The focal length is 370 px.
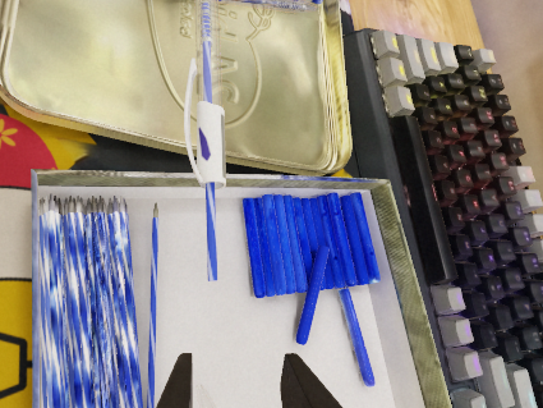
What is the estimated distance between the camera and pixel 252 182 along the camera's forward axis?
0.196 m

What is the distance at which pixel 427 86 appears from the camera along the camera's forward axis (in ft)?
1.015

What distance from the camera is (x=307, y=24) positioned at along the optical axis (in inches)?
11.77

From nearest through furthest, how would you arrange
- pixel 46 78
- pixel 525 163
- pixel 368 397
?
pixel 46 78 < pixel 368 397 < pixel 525 163

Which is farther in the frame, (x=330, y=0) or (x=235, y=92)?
(x=330, y=0)

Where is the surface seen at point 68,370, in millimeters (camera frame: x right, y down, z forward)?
(-86, 70, 142)

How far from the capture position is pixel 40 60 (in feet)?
0.565

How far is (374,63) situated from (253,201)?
0.161 metres

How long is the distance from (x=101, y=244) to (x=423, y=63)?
11.02 inches

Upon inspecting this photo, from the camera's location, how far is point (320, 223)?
0.782ft

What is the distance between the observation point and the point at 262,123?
24.5 centimetres

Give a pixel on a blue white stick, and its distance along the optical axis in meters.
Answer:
(53, 301), 0.140 meters

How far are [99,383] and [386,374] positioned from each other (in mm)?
173

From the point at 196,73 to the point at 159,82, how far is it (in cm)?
8.4

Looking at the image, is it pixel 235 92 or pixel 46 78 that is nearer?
pixel 46 78

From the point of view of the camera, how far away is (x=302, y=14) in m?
0.299

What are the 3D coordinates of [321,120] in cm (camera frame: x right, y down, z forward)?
(3.1, -5.9, 27.6)

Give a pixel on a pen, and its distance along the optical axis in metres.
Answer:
(211, 132), 0.125 metres

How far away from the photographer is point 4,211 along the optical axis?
0.147 meters
